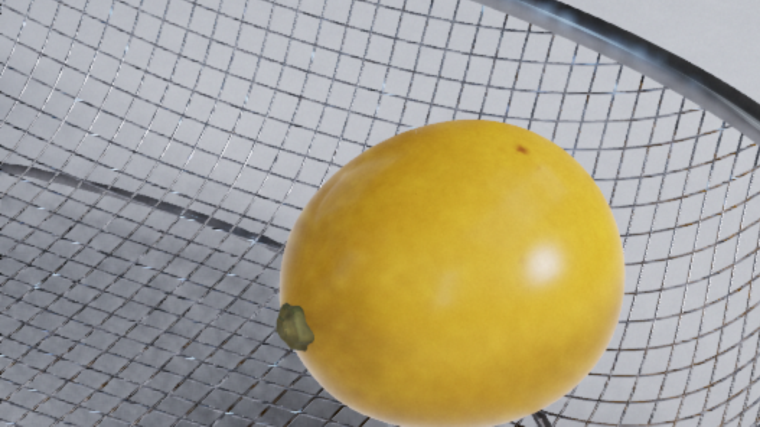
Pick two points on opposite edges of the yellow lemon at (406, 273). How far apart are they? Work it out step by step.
Actual size ≈ 6.3 cm
Endpoints: (279, 273), (624, 273)
Size in the image = 624 − 279 = 345 px
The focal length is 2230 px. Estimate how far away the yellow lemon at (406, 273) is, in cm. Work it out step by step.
Depth = focal length × actual size / size in the image = 2230 × 6.3 / 345 = 40.7 cm
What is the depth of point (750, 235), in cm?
53.8
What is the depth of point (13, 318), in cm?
45.7
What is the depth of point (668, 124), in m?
0.587
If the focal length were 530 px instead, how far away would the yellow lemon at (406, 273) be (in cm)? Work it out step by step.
Depth = focal length × actual size / size in the image = 530 × 6.3 / 345 = 9.7 cm
